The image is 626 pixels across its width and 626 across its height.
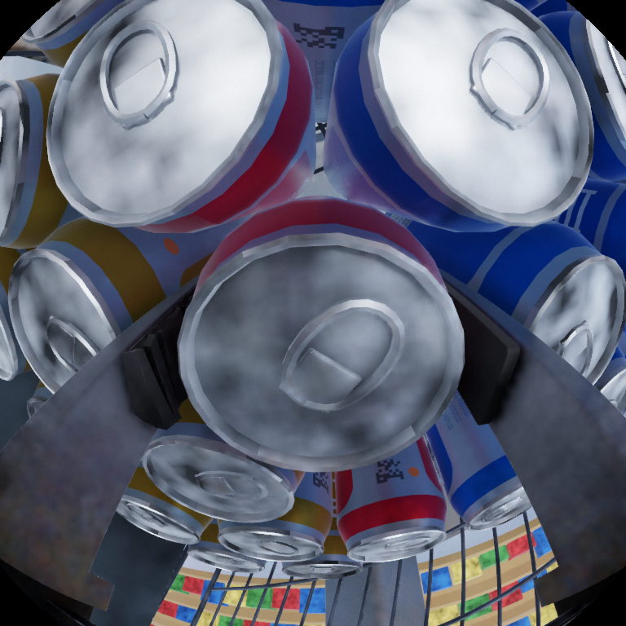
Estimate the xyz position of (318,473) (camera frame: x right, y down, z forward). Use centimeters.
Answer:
(0.3, 8.5, 13.0)

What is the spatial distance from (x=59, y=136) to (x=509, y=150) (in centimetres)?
9.6

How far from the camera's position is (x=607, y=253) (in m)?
0.06

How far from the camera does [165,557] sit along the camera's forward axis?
0.13 metres

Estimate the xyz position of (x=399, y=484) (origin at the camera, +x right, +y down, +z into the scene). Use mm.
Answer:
(44, 87, 117)

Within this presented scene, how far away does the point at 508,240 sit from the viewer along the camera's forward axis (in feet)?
0.20

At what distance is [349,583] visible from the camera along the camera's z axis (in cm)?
34.5

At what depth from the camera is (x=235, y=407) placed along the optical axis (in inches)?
2.19

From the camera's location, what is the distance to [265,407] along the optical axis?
55mm

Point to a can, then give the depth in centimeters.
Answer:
(355, 364), 5.0 centimeters

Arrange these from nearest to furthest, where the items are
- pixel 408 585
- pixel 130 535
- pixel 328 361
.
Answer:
pixel 328 361, pixel 130 535, pixel 408 585

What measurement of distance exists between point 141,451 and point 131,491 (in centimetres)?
10.1

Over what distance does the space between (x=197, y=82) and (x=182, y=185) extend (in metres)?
0.02

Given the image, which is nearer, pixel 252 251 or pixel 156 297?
pixel 252 251

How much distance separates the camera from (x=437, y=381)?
0.05 metres

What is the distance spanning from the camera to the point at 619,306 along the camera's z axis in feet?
0.16

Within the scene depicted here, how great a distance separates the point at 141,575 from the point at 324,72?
313 mm

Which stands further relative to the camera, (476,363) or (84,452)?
(476,363)
